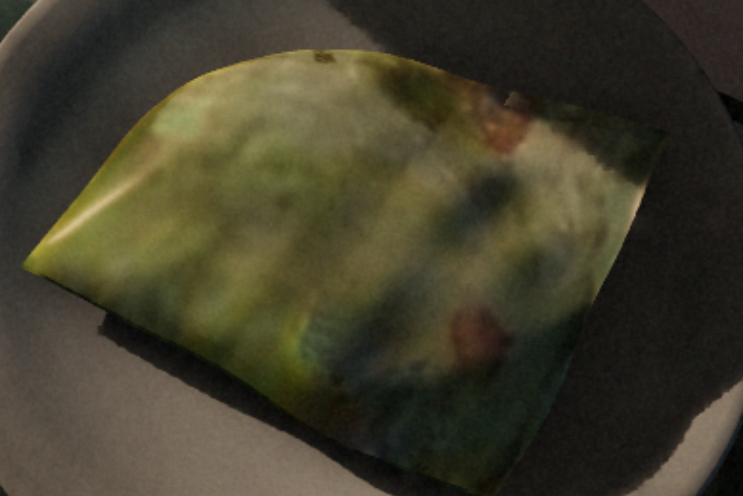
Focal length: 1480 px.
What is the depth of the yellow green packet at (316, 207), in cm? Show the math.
Actual size ≈ 10.7 cm
Edges: (132, 127), (583, 323)
Apparent size = √((583 - 132)² + (323 - 127)²) = 492 px
Depth = focal length · actual size / apparent size = 1480 · 10.7 / 492 = 32.2 cm
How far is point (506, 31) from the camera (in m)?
0.36
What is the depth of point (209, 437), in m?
0.32
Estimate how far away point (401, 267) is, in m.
0.31
